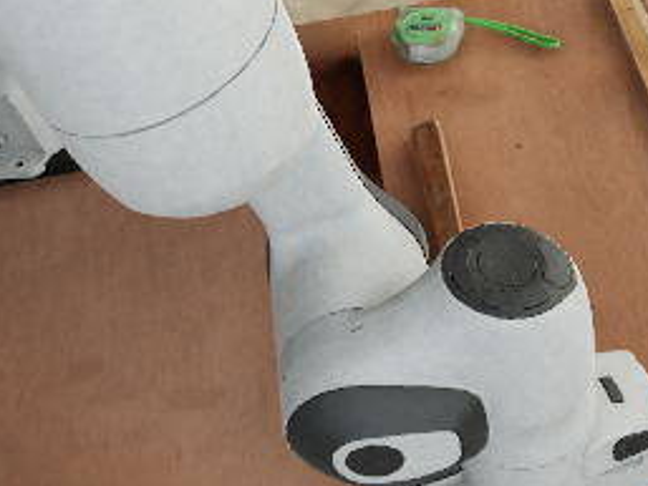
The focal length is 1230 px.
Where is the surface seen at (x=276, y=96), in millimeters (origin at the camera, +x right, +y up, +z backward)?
(-19, 59, -499)

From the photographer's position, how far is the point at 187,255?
3.834 feet

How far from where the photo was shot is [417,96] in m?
1.205

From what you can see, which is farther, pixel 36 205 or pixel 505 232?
pixel 36 205

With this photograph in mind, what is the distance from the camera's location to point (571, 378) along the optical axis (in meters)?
0.649

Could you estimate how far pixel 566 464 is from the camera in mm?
703

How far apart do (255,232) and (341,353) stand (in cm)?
53.2

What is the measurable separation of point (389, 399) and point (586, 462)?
0.487 ft

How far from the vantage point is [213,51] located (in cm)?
46.8

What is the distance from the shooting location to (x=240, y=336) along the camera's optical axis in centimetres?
108.7

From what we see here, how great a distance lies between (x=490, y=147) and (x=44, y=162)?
45.4cm

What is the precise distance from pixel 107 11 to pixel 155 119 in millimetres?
49

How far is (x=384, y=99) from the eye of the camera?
1211 mm

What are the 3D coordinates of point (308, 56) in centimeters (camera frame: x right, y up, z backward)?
(-1.6, 20.4, -134.7)

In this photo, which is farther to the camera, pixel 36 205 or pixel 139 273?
pixel 36 205

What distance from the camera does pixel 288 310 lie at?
69.8 centimetres

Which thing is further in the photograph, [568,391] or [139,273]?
[139,273]

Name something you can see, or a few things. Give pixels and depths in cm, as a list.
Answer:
- tape measure (442,36): 121.3 cm
